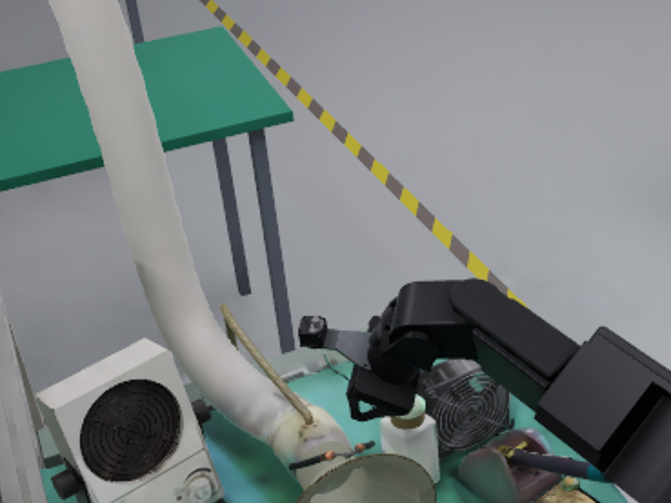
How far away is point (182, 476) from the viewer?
4.278 ft

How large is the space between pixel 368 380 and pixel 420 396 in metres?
0.25

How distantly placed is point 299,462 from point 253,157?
1.22 metres

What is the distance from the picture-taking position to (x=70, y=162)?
216.3 cm

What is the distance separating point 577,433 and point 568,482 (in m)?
0.40

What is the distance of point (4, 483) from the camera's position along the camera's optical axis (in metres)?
1.41

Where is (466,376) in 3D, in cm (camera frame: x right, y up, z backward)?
(16.3, -15.6, -134.7)

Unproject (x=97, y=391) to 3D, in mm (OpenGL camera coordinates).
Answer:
(-262, -155, -1227)

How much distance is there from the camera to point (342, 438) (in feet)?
4.24

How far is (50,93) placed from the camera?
95.87 inches

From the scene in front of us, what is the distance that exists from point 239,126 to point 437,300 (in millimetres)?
1250

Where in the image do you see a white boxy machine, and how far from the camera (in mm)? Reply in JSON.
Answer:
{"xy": [148, 487], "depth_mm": 1281}

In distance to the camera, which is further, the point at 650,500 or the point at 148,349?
the point at 148,349

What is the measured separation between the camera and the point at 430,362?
3.546 ft

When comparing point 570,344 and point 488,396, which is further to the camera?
point 488,396

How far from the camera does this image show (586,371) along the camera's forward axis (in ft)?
3.09

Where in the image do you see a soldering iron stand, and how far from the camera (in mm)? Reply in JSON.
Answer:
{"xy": [493, 476], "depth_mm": 1305}

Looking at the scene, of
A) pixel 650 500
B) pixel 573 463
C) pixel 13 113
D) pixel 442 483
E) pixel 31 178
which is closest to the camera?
pixel 650 500

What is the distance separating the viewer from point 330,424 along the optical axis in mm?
1306
